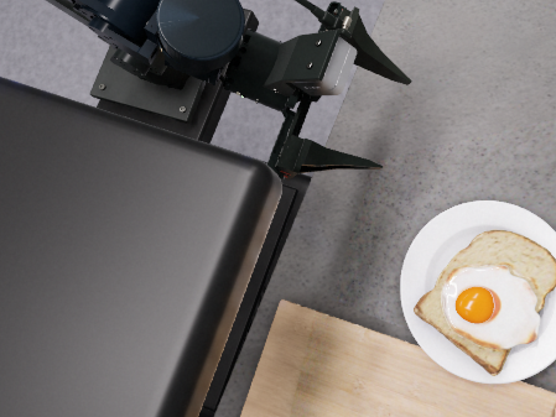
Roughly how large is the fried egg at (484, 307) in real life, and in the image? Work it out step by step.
True size: about 10.2 cm
Edge pixels: (443, 311), (535, 304)
Size in the image = sqrt((535 - 443)^2 + (311 - 304)^2) = 92 px
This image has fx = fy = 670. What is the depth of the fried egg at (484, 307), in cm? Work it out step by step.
Depth = focal length * true size / size in the image = 670 * 10.2 / 92 = 74.3 cm
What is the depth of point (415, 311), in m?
0.75
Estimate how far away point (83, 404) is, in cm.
38.1
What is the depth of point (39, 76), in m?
1.83
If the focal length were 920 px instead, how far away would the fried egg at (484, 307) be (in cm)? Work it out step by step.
Depth = focal length * true size / size in the image = 920 * 10.2 / 92 = 102.0 cm
